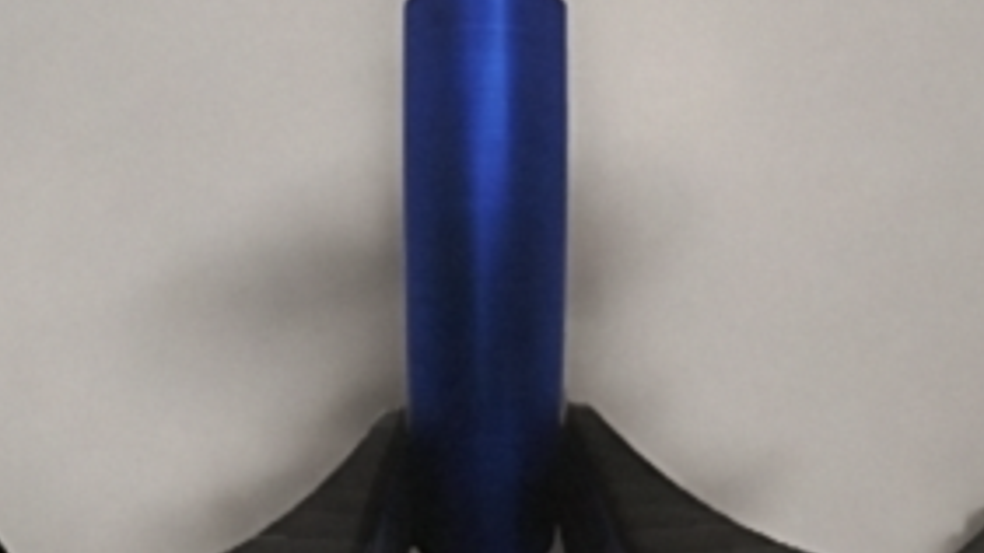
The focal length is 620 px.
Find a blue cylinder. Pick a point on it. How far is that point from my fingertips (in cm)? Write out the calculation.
Where the fingertips would meet: at (482, 446), depth ≈ 12.5 cm
Blue cylinder: at (463, 323), depth ≈ 9.4 cm
Forward = object depth - fingertip depth = 9.4 - 12.5 = -3.1 cm
Right of the fingertips ≈ -0.3 cm
Down from the fingertips ≈ -2.2 cm
Total distance = sqrt(forward^2 + right^2 + down^2) = sqrt((-3.1)^2 + (-0.3)^2 + (-2.2)^2) = 3.8 cm
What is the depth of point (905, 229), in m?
0.13
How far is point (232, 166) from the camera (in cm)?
12.4
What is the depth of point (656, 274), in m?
0.13
